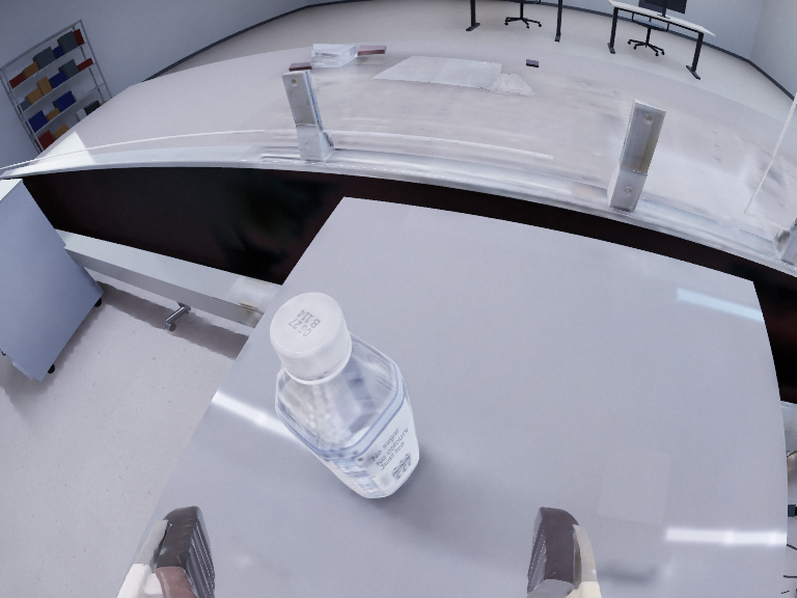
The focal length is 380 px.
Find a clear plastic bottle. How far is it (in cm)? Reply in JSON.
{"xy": [375, 423], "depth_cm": 16.7}
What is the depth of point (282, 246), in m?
0.996
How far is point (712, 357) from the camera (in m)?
0.304
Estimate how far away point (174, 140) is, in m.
1.084
